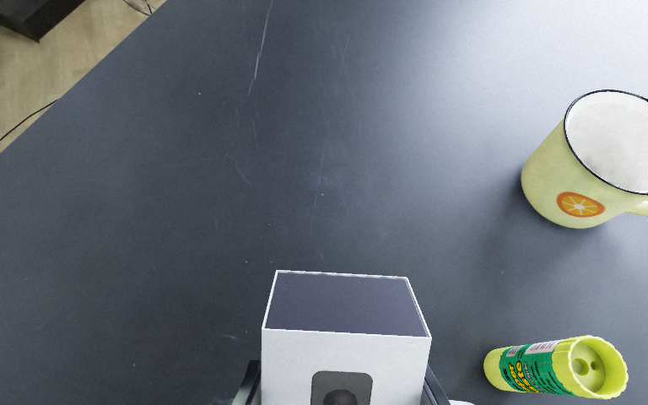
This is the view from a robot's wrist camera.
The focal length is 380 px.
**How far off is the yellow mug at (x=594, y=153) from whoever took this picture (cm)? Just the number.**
36.0

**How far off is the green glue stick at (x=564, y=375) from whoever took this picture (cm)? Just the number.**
20.0

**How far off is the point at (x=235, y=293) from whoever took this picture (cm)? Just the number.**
32.2

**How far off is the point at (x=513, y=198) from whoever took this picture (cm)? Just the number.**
36.1

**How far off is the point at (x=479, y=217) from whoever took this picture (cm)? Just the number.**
35.3

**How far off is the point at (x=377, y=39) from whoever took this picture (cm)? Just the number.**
44.7

